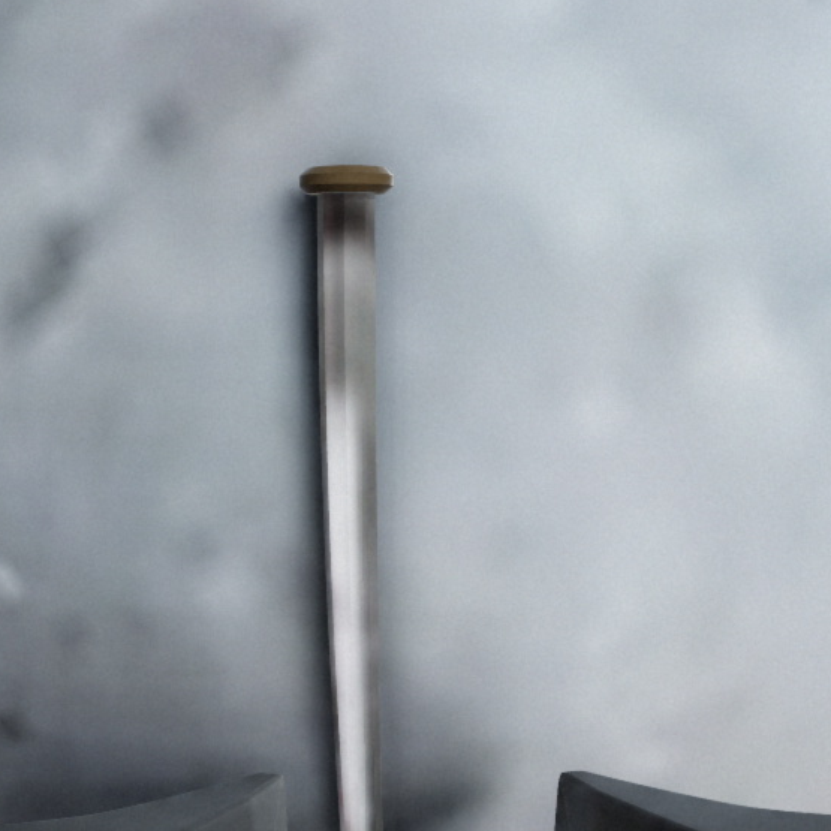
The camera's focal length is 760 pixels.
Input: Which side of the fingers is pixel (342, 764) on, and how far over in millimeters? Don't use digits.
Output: left by nine millimetres
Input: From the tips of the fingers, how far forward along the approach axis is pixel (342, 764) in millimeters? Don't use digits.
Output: seven millimetres
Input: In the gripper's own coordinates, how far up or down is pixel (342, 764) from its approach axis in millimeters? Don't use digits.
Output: up by four millimetres
